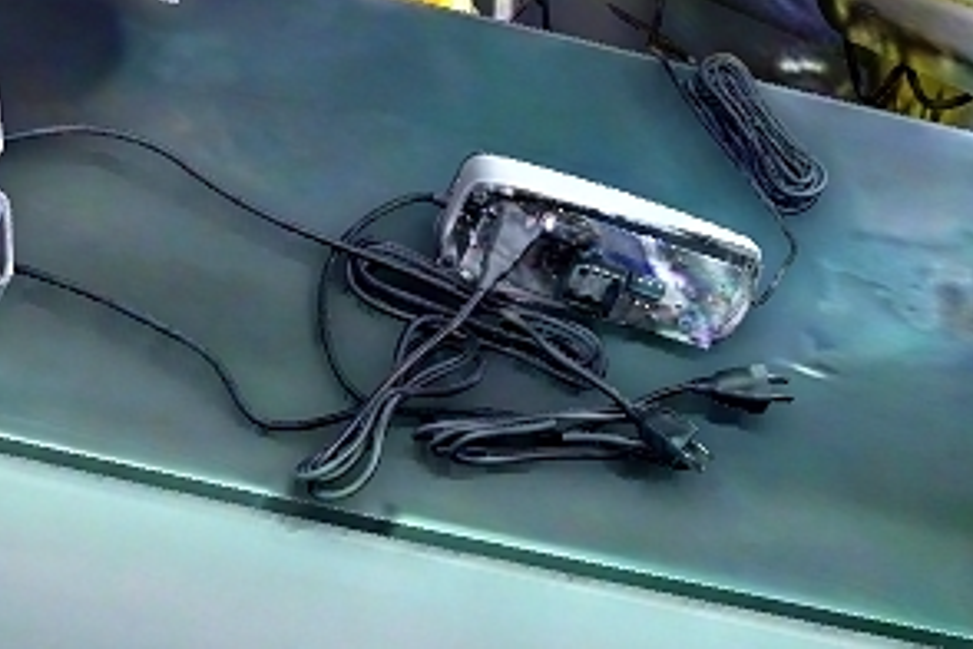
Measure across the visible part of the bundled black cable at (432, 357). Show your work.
True size: about 5.0 cm
Opposite edges: (400, 331), (469, 387)
Apparent size = sqrt((469 - 400)^2 + (387 - 331)^2) = 89 px
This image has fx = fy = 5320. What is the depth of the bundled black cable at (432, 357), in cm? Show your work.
Distance = focal length * true size / apparent size = 5320 * 5.0 / 89 = 298.9 cm
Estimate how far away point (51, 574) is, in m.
2.92
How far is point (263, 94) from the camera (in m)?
3.15
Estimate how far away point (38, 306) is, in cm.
300.5
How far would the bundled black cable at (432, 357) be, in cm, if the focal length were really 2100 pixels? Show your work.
Distance = focal length * true size / apparent size = 2100 * 5.0 / 89 = 118.0 cm
